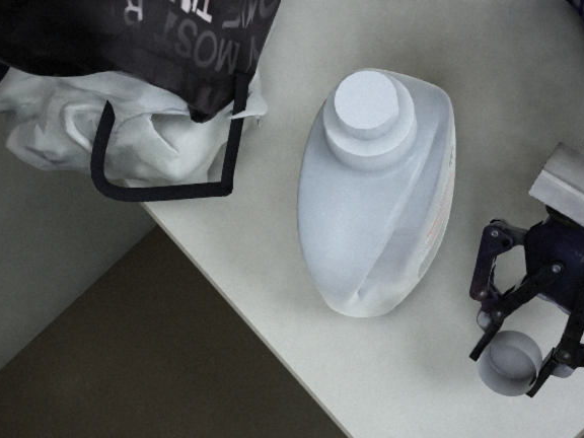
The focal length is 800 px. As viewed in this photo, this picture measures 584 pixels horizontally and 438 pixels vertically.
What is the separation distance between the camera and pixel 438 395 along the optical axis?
2.367ft

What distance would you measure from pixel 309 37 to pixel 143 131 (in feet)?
0.696

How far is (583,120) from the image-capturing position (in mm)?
759

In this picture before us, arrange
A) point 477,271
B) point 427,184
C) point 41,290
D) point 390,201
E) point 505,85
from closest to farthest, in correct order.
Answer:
point 390,201, point 427,184, point 477,271, point 505,85, point 41,290

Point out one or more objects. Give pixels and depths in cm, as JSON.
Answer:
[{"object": "white laundry detergent bottle", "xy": [388, 149], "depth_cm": 49.4}]

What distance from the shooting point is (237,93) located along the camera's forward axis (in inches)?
26.26

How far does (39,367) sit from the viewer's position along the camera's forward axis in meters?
1.739

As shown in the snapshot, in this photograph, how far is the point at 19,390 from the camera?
1733mm

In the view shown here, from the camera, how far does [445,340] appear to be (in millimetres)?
731

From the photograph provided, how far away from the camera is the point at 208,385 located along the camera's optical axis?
5.507 ft

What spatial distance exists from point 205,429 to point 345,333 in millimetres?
999

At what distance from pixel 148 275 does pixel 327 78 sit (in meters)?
1.044

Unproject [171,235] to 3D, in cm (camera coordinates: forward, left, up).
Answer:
(79.0, 11.9, -1.7)

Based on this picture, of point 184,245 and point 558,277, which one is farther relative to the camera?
point 184,245

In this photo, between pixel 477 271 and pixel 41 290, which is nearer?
pixel 477 271

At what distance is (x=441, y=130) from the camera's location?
55.2 centimetres

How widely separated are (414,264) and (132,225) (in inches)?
44.62

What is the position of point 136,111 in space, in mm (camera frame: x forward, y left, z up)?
(705, 138, 96)
